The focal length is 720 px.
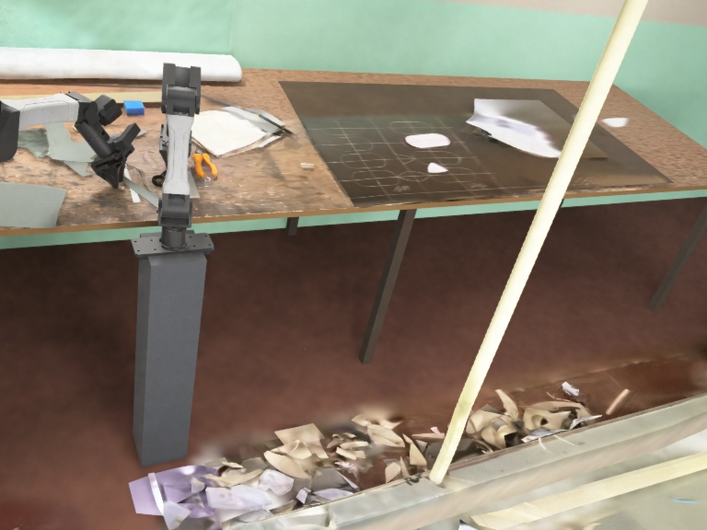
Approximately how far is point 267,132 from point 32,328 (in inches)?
44.38

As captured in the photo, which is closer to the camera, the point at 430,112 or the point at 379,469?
the point at 379,469

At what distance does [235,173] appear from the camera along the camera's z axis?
2.271 meters

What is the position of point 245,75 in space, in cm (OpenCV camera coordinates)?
(-42.3, -74.4, 286.8)

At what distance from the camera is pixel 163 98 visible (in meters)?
1.759

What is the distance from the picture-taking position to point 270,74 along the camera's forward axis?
2.925 m

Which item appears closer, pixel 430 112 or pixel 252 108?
pixel 252 108

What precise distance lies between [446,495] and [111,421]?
112.7cm

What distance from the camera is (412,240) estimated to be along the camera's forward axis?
3669mm

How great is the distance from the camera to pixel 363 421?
2586 millimetres

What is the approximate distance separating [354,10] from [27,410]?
1.929 metres

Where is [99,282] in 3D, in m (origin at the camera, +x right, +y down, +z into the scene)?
(-1.015, 0.068, 2.965)

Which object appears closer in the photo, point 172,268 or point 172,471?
point 172,268

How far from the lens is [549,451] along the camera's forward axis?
254.6cm

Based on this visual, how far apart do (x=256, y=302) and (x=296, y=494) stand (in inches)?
37.26

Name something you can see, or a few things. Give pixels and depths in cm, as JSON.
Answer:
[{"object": "gray sheet", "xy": [18, 212], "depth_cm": 190.3}, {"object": "dark sheet", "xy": [508, 139], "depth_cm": 282.9}, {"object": "long white roll", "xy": [35, 64], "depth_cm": 244.8}]

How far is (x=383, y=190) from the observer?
2365mm

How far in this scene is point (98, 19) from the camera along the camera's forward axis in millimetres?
2593
